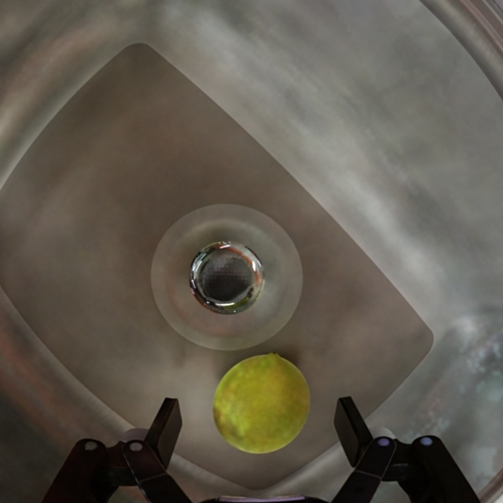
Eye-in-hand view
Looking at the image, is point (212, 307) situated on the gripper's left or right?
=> left
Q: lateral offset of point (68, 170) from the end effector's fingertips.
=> left by 12.0 centimeters
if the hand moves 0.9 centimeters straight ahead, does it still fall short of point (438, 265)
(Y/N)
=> Y
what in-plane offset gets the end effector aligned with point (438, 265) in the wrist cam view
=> right by 12.1 centimeters; up by 7.3 centimeters
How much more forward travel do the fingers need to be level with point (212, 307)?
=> about 2.7 centimeters
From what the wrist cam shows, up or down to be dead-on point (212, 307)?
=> up
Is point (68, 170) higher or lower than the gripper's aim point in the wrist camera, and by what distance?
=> up by 13.5 centimeters
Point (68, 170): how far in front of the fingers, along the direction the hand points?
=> about 1.1 centimeters
